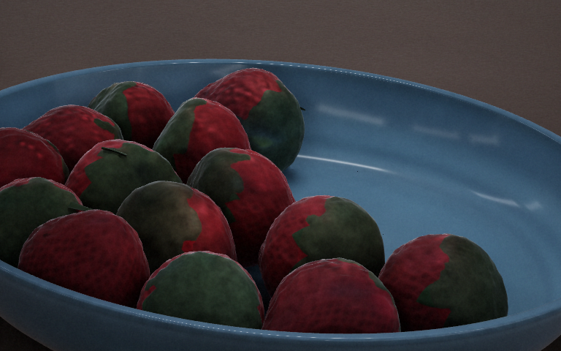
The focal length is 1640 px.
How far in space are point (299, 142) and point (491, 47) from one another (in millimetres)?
199

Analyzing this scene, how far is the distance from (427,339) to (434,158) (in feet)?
0.533

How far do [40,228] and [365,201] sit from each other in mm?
141

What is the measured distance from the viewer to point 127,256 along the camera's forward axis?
0.390m

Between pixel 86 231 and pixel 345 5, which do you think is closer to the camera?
pixel 86 231

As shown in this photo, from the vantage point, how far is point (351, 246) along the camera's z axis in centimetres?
41.3

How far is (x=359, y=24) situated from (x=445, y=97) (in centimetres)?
18.9

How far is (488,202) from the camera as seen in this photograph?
506 mm

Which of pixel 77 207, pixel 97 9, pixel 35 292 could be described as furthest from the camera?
pixel 97 9

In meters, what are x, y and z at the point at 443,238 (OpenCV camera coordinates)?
(0.040, 0.015, 0.405)

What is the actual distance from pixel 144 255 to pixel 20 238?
36mm

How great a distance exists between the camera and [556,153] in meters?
0.494

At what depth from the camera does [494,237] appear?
0.489m

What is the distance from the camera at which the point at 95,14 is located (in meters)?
0.692

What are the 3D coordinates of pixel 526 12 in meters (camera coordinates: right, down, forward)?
(0.112, -0.074, 0.749)

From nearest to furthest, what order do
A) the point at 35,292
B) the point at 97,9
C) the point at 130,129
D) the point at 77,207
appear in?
1. the point at 35,292
2. the point at 77,207
3. the point at 130,129
4. the point at 97,9

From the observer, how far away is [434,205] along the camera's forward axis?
51.0cm

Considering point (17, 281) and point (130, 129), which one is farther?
point (130, 129)

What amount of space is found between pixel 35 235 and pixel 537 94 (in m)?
0.296

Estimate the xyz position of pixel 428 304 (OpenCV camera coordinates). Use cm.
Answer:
(3.6, 3.1, 39.4)

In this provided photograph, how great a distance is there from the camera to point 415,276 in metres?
0.397

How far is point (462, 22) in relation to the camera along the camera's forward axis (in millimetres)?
726

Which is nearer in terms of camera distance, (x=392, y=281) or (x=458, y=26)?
(x=392, y=281)
